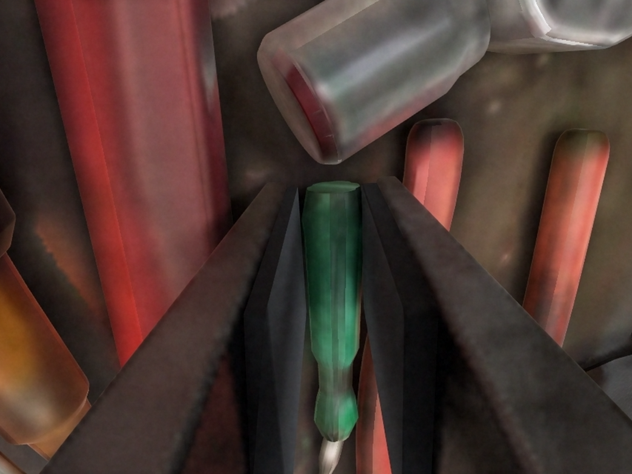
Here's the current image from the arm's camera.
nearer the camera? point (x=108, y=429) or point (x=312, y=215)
point (x=108, y=429)
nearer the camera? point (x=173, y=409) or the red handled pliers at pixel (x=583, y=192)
point (x=173, y=409)
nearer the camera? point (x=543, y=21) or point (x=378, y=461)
point (x=543, y=21)
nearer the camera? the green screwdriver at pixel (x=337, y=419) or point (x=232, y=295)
point (x=232, y=295)
